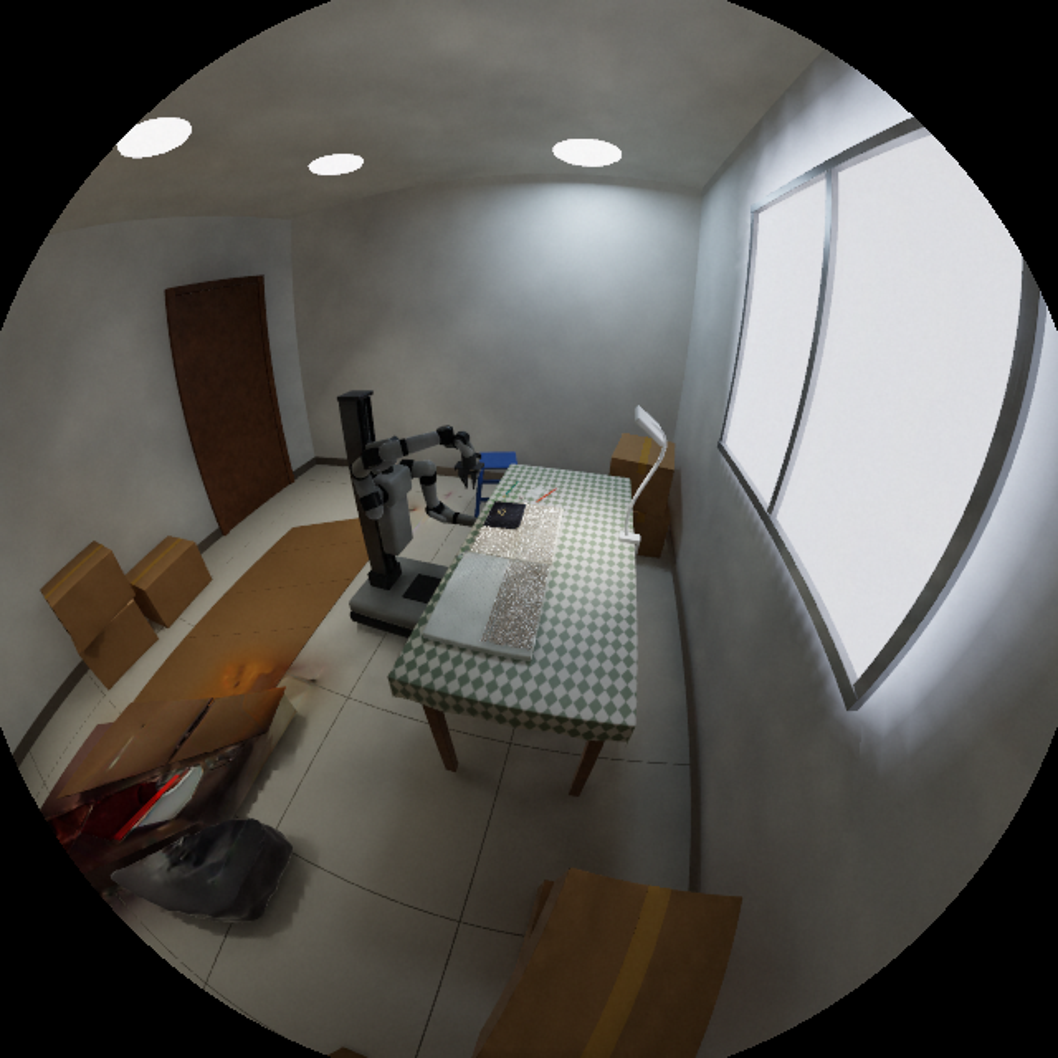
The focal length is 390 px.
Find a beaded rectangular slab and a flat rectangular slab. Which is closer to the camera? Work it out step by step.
Beaded rectangular slab: at (543, 544), depth ≈ 143.6 cm
Flat rectangular slab: at (493, 620), depth ≈ 111.4 cm
Comparison: 111.4 < 143.6
Closer: flat rectangular slab
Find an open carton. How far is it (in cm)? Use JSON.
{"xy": [219, 794], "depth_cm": 92.0}
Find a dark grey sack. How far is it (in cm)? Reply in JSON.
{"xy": [227, 850], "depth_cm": 70.0}
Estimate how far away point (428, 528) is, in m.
2.846
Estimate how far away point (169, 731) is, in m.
1.003
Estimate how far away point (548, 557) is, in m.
1.370
